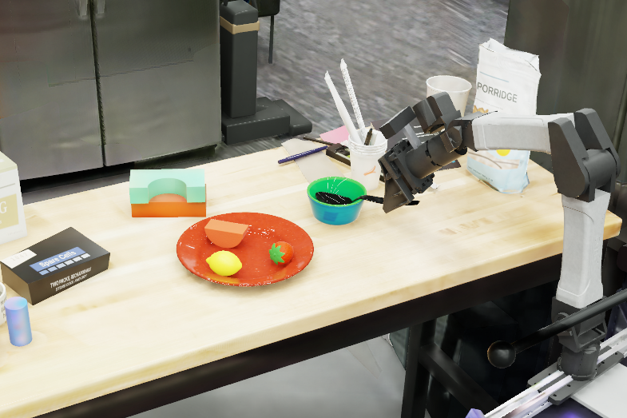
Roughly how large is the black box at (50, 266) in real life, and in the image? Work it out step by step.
Actual size: about 17.8 cm
Edge pixels: (9, 286), (97, 244)
Apparent size = sqrt((97 - 9)^2 + (286 - 244)^2) = 98 px
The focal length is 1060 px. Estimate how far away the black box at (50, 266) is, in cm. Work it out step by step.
Depth = focal length * actual size / apparent size = 1060 * 17.8 / 98 = 192.5 cm
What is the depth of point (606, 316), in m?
2.756
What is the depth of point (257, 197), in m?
2.197
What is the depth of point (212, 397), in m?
3.175
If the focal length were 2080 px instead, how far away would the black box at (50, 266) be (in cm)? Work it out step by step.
Depth = focal length * actual size / apparent size = 2080 * 17.8 / 98 = 377.8 cm
